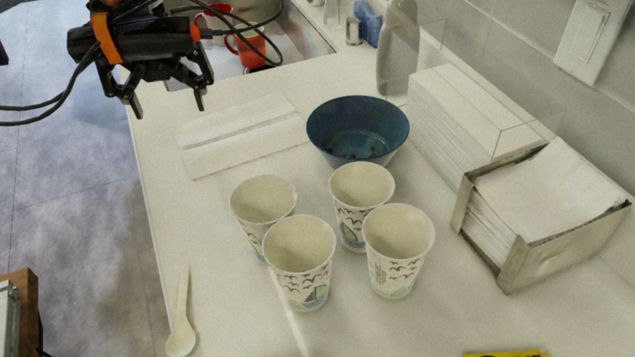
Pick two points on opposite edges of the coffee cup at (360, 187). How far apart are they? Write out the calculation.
True size ≈ 11.0 cm
Endpoints: (340, 232), (372, 162)
Size in the image = sqrt((372 - 340)^2 + (232 - 162)^2) = 77 px
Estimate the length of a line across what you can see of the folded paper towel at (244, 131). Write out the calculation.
True size ≈ 23.4 cm
Endpoints: (181, 152), (297, 114)
Size in the image = sqrt((297 - 181)^2 + (152 - 114)^2) = 122 px
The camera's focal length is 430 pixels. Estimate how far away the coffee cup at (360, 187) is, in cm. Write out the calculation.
Depth = focal length * true size / size in the image = 430 * 11.0 / 77 = 61.4 cm
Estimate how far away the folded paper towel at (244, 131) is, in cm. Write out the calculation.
Depth = focal length * true size / size in the image = 430 * 23.4 / 122 = 82.5 cm
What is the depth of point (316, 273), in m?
0.500
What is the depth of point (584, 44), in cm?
55.3
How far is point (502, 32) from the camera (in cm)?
69.1
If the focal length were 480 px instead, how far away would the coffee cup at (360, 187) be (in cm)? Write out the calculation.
Depth = focal length * true size / size in the image = 480 * 11.0 / 77 = 68.6 cm
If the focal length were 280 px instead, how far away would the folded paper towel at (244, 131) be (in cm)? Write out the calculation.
Depth = focal length * true size / size in the image = 280 * 23.4 / 122 = 53.7 cm
